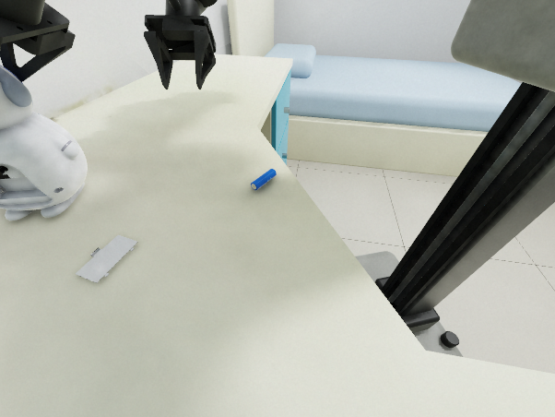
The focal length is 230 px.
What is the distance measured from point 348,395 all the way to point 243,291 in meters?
0.125

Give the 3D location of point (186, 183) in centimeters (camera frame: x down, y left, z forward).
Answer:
(-4.1, 14.6, 37.2)

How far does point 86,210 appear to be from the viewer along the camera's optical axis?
0.325m

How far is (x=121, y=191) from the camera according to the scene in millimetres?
355

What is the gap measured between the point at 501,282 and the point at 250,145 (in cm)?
133.0

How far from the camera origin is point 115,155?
1.403ft

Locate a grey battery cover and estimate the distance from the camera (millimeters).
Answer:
[98,265], 260 millimeters

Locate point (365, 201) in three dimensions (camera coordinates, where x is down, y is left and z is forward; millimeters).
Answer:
(-45, -553, 1449)

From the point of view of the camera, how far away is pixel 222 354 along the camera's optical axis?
0.203m

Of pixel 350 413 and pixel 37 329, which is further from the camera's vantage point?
pixel 37 329

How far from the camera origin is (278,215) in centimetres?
32.4

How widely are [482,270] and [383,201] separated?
1.905 ft

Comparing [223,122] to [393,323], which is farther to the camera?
[223,122]

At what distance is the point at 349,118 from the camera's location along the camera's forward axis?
4.967 ft

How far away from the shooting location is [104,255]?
27.0 centimetres

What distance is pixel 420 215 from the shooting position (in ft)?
4.492

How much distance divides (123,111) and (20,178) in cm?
34.5

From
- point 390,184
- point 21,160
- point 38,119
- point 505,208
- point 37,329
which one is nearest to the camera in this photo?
point 37,329
